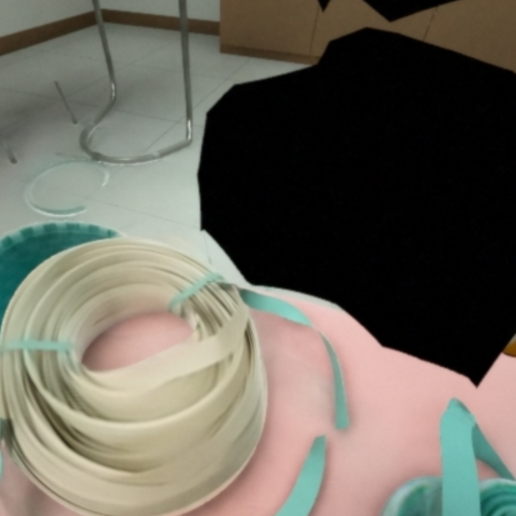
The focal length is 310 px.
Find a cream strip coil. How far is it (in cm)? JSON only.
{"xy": [183, 456], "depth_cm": 16.2}
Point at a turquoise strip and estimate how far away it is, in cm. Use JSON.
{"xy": [461, 509], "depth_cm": 15.3}
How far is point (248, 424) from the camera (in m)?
0.182
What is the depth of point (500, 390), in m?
0.267
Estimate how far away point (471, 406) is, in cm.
25.7
